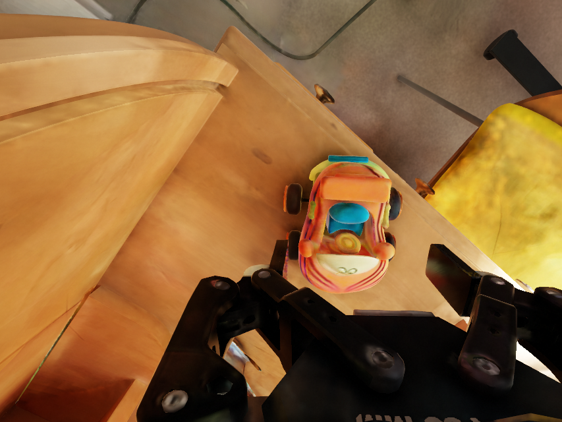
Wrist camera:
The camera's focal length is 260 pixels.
### From the camera, how far is the orange toy car near (342,239)?
The depth is 20.4 centimeters.

### How much farther than pixel (249,417) is pixel (15,147) from the camera?
By about 2.6 centimeters.

### Is pixel (479,234) set back farther from the camera than pixel (255,15)?
No.

### distance from camera to pixel (18,261)?
14.1 centimeters, roughly.

### In this picture, how far from the camera is pixel (26,204)?
Its depth is about 11.5 centimeters.

### Is pixel (37,401) less than 71 centimeters from the camera?
Yes.

### Between the orange toy car near (342,239) and pixel (26,204), what's the distance?
Best guess: 17.9 centimeters.

